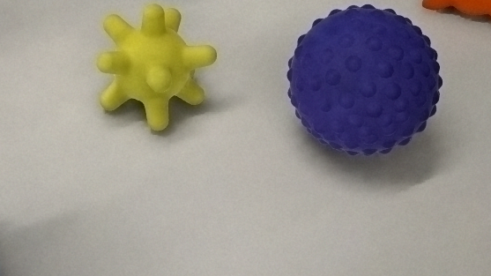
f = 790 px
Estimate the purple ball at pixel column 353, row 77's real width, not how big it looks in the image. In centimetres, please. Reply in plain English.
The purple ball at pixel column 353, row 77 measures 8.0 cm across.
In this picture, how far from the camera is the purple ball at pixel column 353, row 77? In centimetres, please. Reply in plain English.
The distance between the lens and the purple ball at pixel column 353, row 77 is 41.4 cm.
